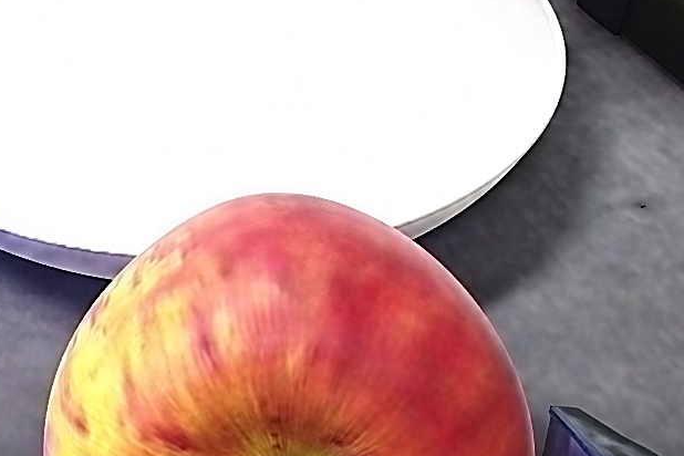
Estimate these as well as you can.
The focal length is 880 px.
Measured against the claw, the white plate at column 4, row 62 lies left.
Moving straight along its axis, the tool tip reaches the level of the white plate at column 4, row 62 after 15.2 cm.
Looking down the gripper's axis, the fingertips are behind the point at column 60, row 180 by 10.2 cm.
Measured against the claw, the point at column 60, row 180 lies left.
